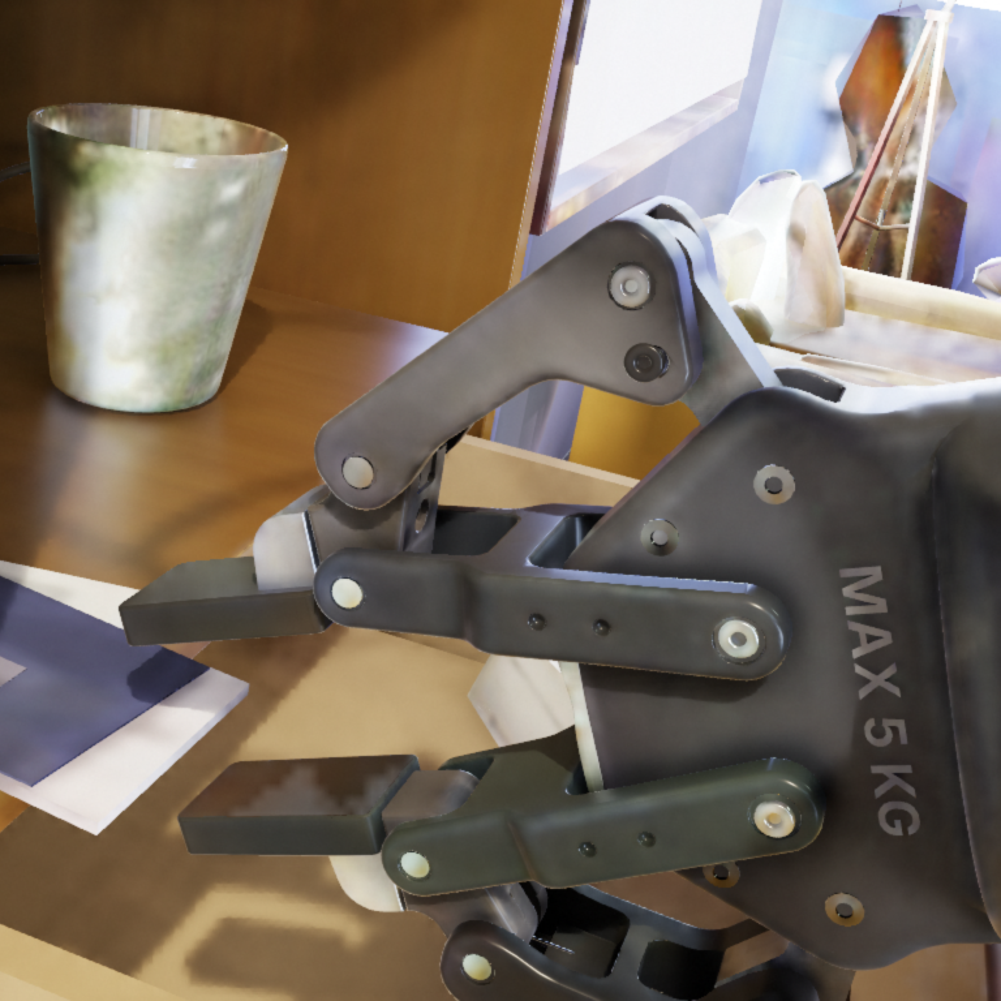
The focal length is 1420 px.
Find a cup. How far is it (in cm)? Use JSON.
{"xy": [124, 316], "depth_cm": 38.6}
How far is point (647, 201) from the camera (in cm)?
19.4
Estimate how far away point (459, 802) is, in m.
0.226
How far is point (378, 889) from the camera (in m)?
0.229
